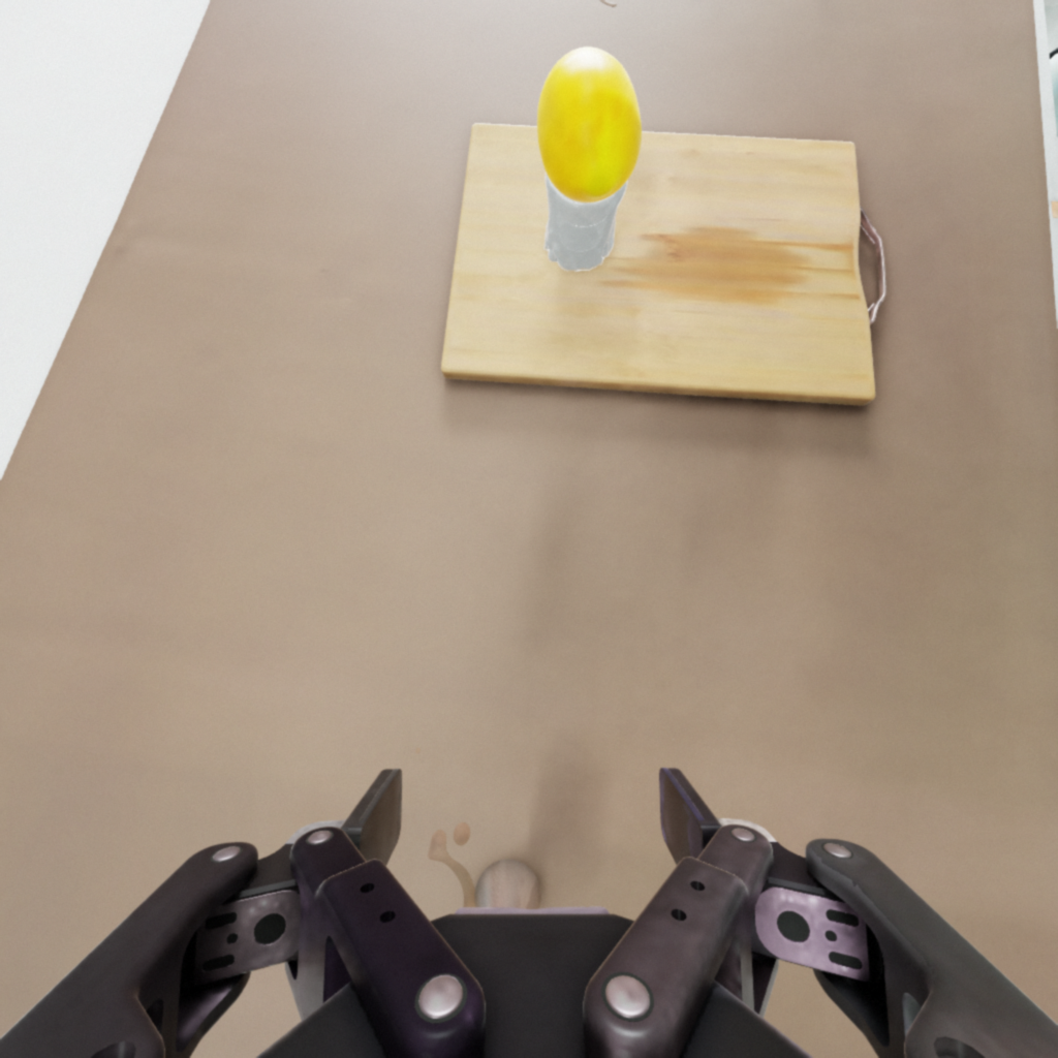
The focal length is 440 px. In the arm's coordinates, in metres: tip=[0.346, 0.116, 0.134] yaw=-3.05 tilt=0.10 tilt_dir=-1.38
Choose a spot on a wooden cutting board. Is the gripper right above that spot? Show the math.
Wooden cutting board: at (779, 237)
Where the gripper would land: (532, 705)
Gap right in the image: about 0.204 m
Gap up in the image: about 0.362 m
Image right, in the arm's axes = (cos(yaw), sin(yaw)) = (cos(-3.05), sin(-3.05)) = (-0.996, -0.091)
Image up, in the arm's axes = (-sin(yaw), cos(yaw)) = (0.091, -0.996)
Move = gap right * image right + gap up * image up = 0.204 * (-0.996, -0.091) + 0.362 * (0.091, -0.996) = (-0.170, -0.379) m
Goal = tip + move = (0.346, 0.116) + (-0.170, -0.379) = (0.176, -0.263) m
Distance to move = sqrt((-0.170)^2 + (-0.379)^2) = 0.415 m
Lined up (within 0.02 m)? 0.415 >= 0.02, so no
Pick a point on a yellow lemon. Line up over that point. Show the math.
Yellow lemon: at (589, 132)
Where the gripper would land: (532, 705)
Gap right in the image: about 0.035 m
Gap up in the image: about 0.329 m
Image right, in the arm's axes = (cos(yaw), sin(yaw)) = (cos(-3.05), sin(-3.05)) = (-0.996, -0.091)
Image up, in the arm's axes = (-sin(yaw), cos(yaw)) = (0.091, -0.996)
Move = gap right * image right + gap up * image up = 0.035 * (-0.996, -0.091) + 0.329 * (0.091, -0.996) = (-0.005, -0.331) m
Goal = tip + move = (0.346, 0.116) + (-0.005, -0.331) = (0.341, -0.215) m
Distance to move = sqrt((-0.005)^2 + (-0.331)^2) = 0.331 m
Lined up before moving (within 0.02 m)? 0.331 >= 0.02, so no
